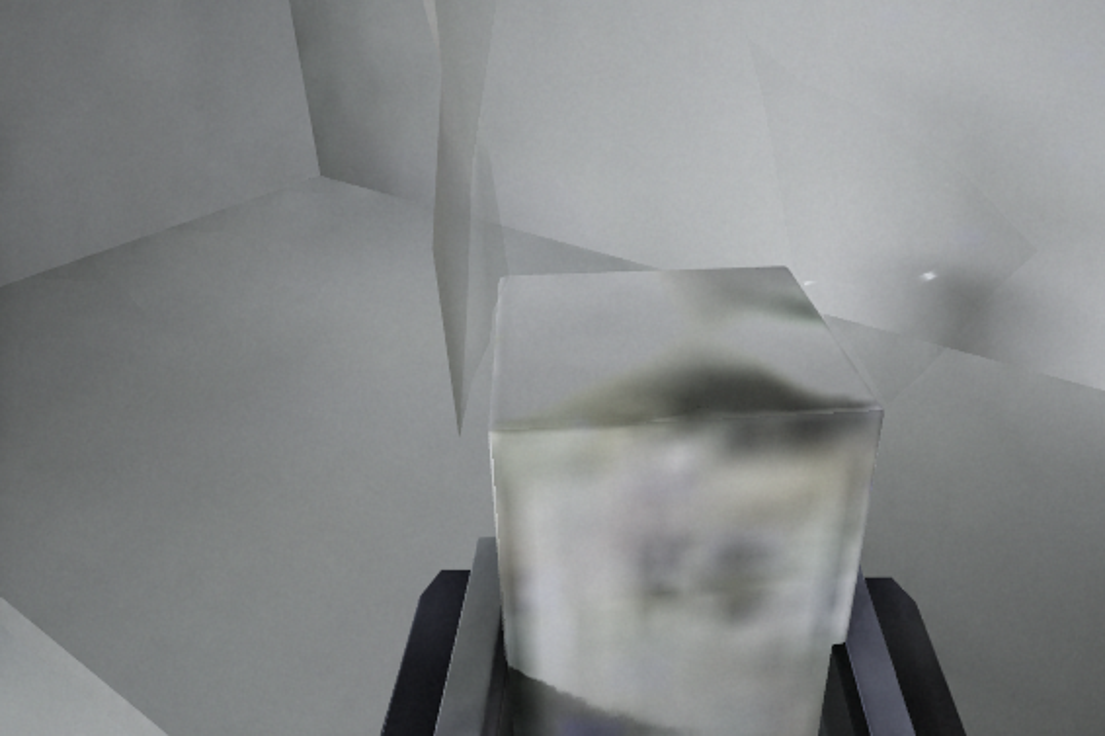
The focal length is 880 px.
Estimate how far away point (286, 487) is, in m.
0.26
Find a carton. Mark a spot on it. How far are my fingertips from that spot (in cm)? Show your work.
Where the fingertips would meet: at (663, 578), depth: about 12.5 cm
Carton: at (711, 541), depth: about 9.3 cm
Forward = object depth - fingertip depth = 9.3 - 12.5 = -3.2 cm
Right of the fingertips: about 0.4 cm
Down from the fingertips: about -1.2 cm
Straight-line distance = sqrt(forward^2 + right^2 + down^2) = sqrt((-3.2)^2 + 0.4^2 + (-1.2)^2) = 3.4 cm
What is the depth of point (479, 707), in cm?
9.4
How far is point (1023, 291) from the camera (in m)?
0.31
